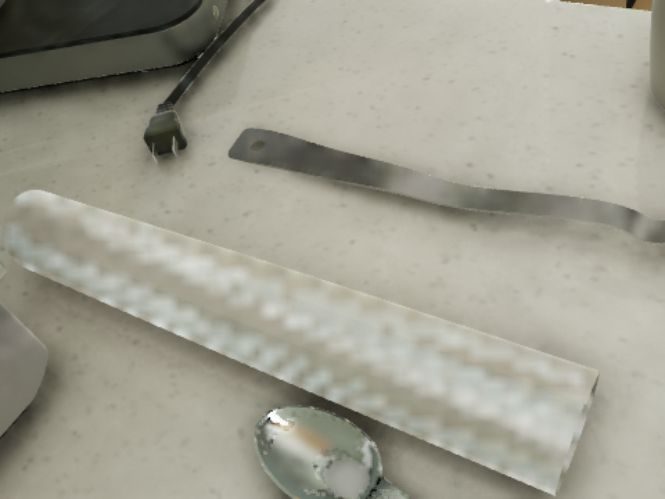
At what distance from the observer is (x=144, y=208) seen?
407mm

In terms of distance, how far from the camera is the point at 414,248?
0.342 metres

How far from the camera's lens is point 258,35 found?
1.648ft

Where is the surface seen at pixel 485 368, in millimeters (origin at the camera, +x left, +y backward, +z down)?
(-52, -249, 40)

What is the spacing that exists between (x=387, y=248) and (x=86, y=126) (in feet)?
0.793

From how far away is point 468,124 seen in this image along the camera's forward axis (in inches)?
15.39

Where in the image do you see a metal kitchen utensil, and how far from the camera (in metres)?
[279, 147], 0.409 metres

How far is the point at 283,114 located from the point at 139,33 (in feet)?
0.379

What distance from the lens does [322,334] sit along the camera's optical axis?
27.4cm

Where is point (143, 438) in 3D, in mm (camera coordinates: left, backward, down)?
(80, -307, 80)

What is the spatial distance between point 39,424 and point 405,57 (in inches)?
11.36

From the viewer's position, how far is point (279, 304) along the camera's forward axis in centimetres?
28.5

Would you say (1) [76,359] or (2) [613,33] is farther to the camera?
(2) [613,33]

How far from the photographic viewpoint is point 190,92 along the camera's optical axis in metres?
0.475

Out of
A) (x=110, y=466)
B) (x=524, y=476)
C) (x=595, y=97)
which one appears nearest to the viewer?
(x=524, y=476)

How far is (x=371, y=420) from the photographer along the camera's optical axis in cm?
28.8

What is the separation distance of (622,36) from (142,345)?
308 millimetres

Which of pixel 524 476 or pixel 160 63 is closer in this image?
pixel 524 476
